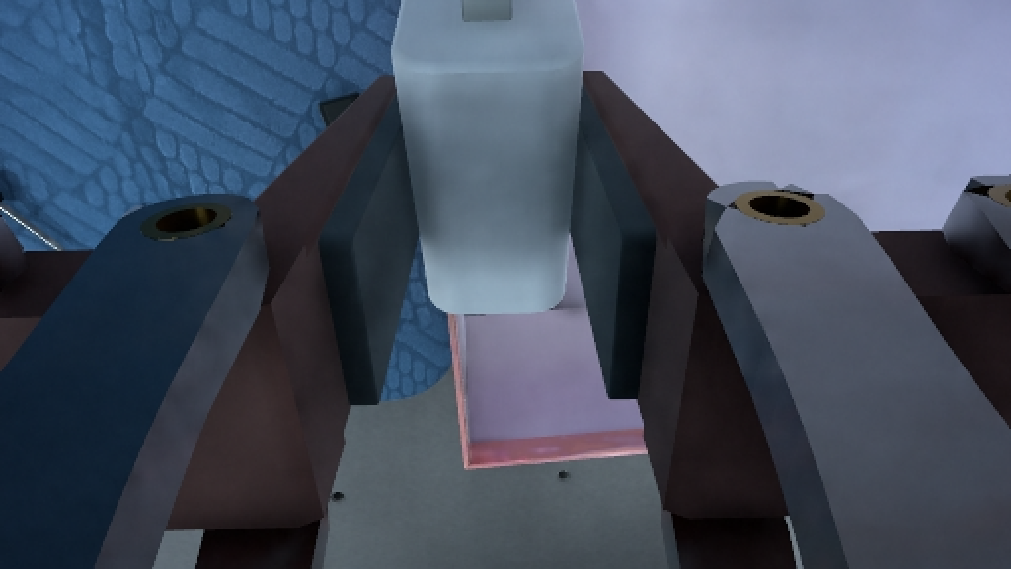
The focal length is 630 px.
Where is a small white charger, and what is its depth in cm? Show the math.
Position in the image: (504, 224)
Edges: (406, 157), (574, 157)
Size in pixels = 574 − 406 = 168 px
True size ≈ 2.3 cm
Depth = focal length × true size / size in pixels = 630 × 2.3 / 168 = 8.6 cm
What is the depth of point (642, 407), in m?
0.062
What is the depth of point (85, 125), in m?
0.301
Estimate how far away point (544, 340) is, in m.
0.341
